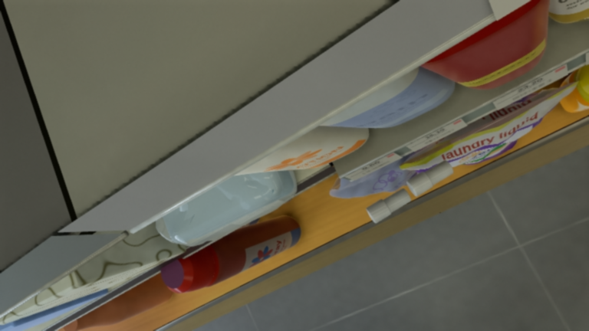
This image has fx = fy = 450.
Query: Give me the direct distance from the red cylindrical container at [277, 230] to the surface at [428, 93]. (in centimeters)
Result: about 47.0 centimetres
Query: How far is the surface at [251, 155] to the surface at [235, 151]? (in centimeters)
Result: about 1.0 centimetres
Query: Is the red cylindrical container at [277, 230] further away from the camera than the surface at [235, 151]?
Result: yes
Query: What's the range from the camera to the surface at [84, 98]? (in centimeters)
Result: about 17.2 centimetres
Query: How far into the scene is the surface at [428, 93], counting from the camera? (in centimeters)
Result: about 30.3 centimetres
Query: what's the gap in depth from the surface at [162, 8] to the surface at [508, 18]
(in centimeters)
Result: about 4.3 centimetres
